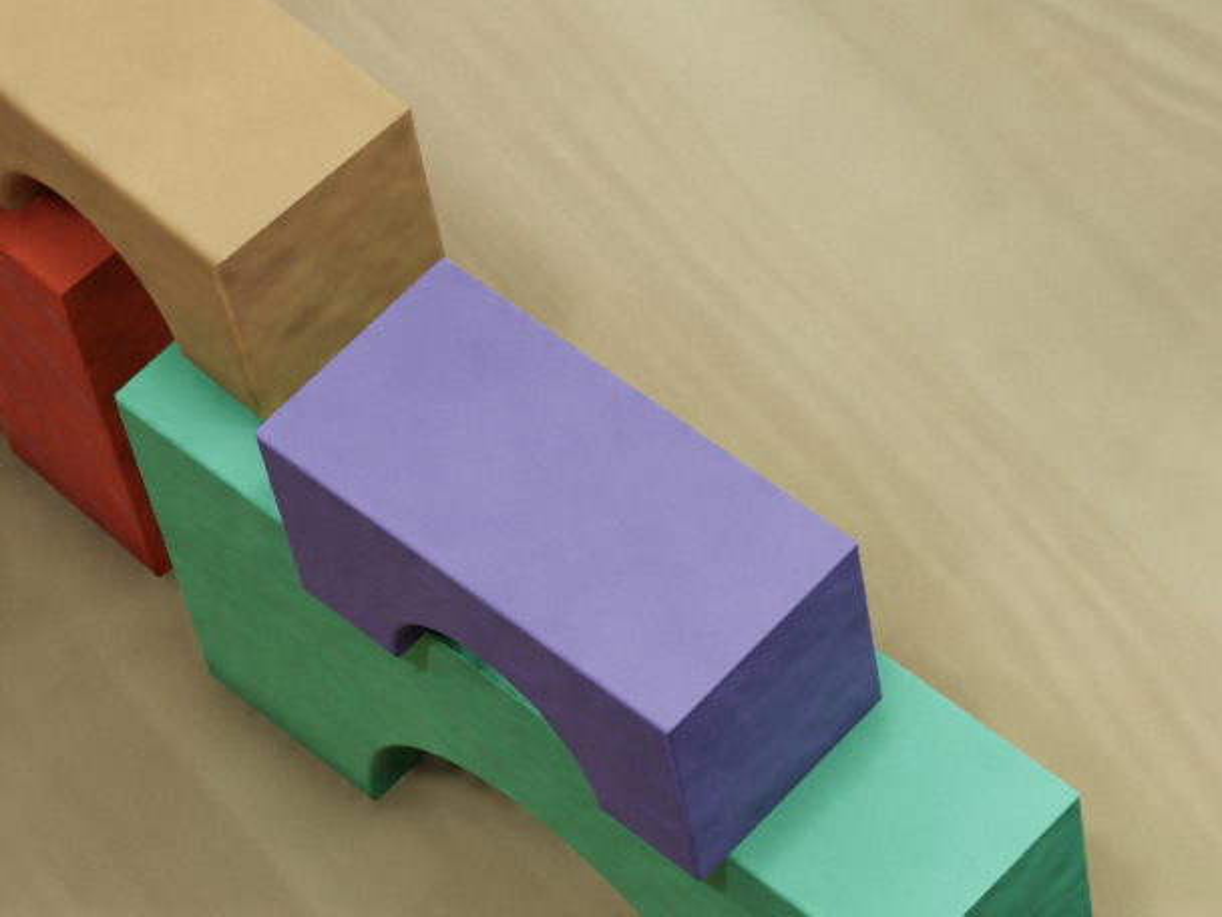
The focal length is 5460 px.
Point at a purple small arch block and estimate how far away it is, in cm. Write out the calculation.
Location: (591, 549)
Opposite edges: (319, 372), (829, 750)
Size in pixels = sqrt((829 - 319)**2 + (750 - 372)**2) = 635 px
Real size ~ 8.4 cm
Distance = focal length * real size / size in pixels = 5460 * 8.4 / 635 = 72.2 cm
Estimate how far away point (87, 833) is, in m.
0.815
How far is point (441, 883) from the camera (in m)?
0.804
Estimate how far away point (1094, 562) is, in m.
0.825
